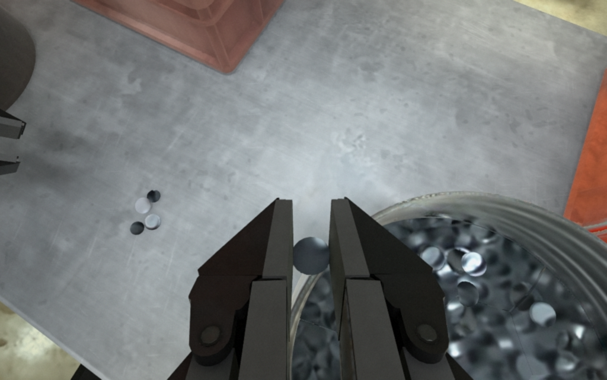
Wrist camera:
Operator: How far does the camera sit from the cylindrical container at (571,245)?
A. 156 millimetres B. 77 millimetres
Robot: A
Operator: please estimate depth for the spot at pixel (467,311)
A. 171 millimetres B. 273 millimetres
Robot: A
Operator: What distance is the spot at pixel (456,358) from the camera at?
A. 164 millimetres B. 116 millimetres
Robot: A
Operator: how far away is the spot at pixel (595,206) from the camera in this shot
A. 163 millimetres B. 289 millimetres C. 92 millimetres
Robot: B
Operator: Which has the larger depth value, the spot at pixel (229,2) or the spot at pixel (454,285)?
A. the spot at pixel (454,285) B. the spot at pixel (229,2)
Robot: B
Operator: Range to the spot at pixel (570,230)?
A. 147 millimetres B. 917 millimetres C. 498 millimetres D. 271 millimetres
Robot: A
